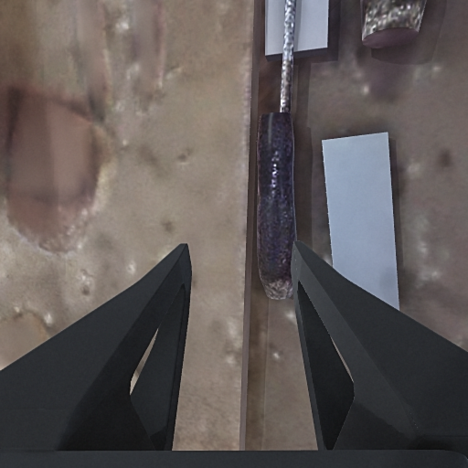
To line the gripper up with the dark purple screwdriver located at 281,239, it needs to move 1.0 inches right.
Straight-line range from the fingertips to the grey rectangular block located at 317,25: 5.5 inches.
The gap between the jaw tips and the spot at pixel 374,19 is about 5.3 inches.
The gap between the jaw tips and the spot at pixel 263,123 is about 3.6 inches.
I need to move sideways to line up with the spot at pixel 371,191, and the move is 3.0 inches right.
Ignoring sideways offset, the dark purple screwdriver is ahead of the fingertips along the gripper's pointing direction by 2.1 inches.
Along the tool axis, the spot at pixel 371,191 sits beyond the tool tip by 2.7 inches.
